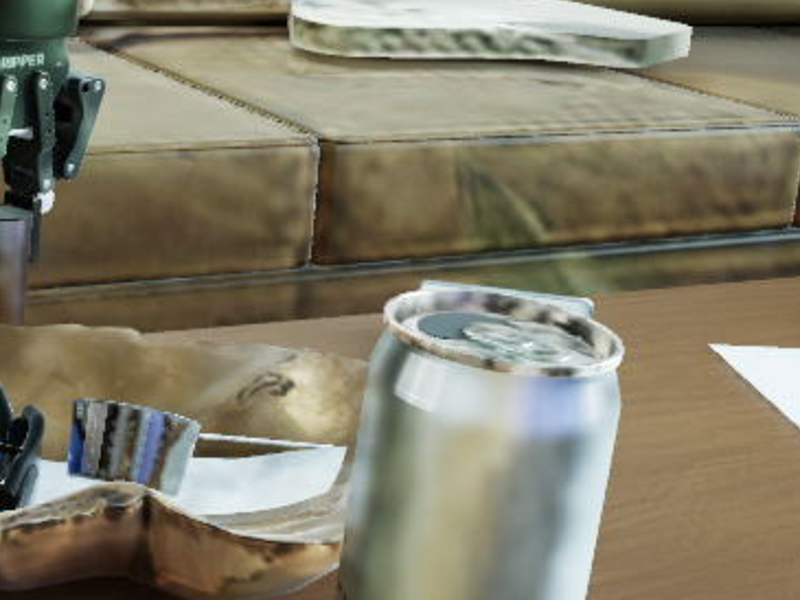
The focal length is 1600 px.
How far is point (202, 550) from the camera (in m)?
0.574
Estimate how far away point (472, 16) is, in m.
1.879
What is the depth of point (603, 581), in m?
0.657
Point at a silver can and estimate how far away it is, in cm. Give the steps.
Pixel: (538, 408)
Endpoints: (355, 457), (604, 493)
Size in the image = √((604 − 355)² + (493 − 457)²) = 252 px
Real size ≈ 5.5 cm
Distance from the camera = focal length × real size ÷ size in the image = 1600 × 5.5 ÷ 252 = 34.9 cm
